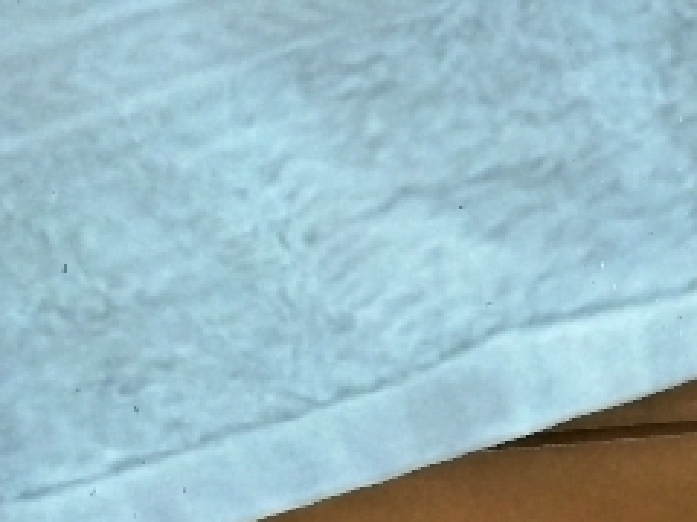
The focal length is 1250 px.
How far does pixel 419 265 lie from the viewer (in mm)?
179

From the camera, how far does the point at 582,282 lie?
0.567 feet

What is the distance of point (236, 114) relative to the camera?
18.6 cm

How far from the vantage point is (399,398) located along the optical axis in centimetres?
18.3

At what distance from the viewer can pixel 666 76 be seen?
17.0 centimetres

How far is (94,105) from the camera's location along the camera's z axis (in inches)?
7.60

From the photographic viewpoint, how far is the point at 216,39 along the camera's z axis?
0.186 m

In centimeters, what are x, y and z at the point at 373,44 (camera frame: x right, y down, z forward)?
(0.4, -3.0, 18.1)

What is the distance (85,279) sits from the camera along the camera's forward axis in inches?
7.59

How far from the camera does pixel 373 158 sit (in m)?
0.179
